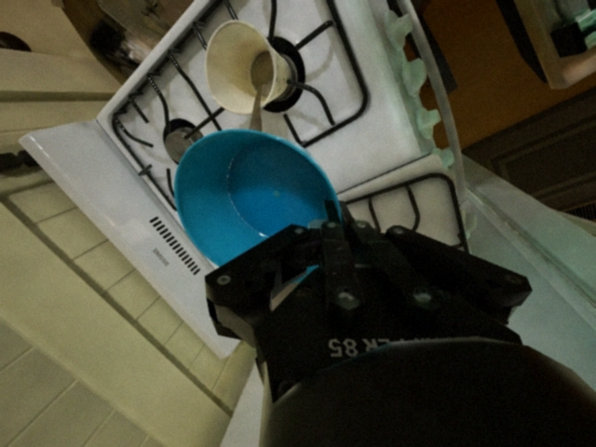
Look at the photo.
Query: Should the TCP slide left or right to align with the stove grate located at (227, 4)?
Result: left
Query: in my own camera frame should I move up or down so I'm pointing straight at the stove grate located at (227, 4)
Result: up
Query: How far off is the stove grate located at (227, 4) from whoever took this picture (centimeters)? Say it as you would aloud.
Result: twenty-nine centimetres
